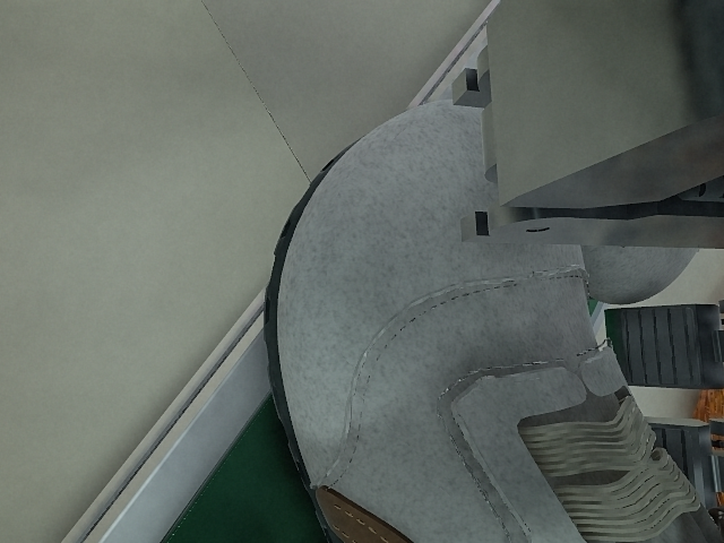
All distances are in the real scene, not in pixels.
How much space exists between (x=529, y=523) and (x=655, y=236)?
4.8cm

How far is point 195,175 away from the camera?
164 millimetres

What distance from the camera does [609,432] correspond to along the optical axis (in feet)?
0.27

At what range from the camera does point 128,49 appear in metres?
0.15

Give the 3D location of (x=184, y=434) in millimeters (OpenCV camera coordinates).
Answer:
(-36, 34, 97)

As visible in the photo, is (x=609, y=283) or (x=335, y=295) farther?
(x=609, y=283)

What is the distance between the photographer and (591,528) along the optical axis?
75 mm

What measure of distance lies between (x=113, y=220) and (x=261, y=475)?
0.10 m

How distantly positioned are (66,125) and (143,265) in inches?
1.88

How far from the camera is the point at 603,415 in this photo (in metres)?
0.09

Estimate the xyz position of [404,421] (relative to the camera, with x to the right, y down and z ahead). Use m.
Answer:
(0.007, 0.026, 0.083)

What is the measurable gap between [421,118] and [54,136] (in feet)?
0.38

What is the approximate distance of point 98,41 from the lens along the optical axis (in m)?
0.15

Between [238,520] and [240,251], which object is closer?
[238,520]

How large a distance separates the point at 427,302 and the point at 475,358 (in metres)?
0.01

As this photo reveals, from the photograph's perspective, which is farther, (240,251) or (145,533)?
(240,251)

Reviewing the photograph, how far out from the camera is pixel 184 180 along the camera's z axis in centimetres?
16.2

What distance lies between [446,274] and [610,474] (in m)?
0.04

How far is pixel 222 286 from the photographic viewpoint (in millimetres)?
168

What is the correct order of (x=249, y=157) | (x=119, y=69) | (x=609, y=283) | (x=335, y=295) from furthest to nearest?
1. (x=249, y=157)
2. (x=119, y=69)
3. (x=609, y=283)
4. (x=335, y=295)

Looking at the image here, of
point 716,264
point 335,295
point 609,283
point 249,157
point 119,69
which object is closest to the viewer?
point 335,295

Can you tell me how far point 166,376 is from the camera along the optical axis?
0.519 feet

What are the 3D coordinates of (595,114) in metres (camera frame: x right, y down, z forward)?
(0.020, -0.014, 0.041)
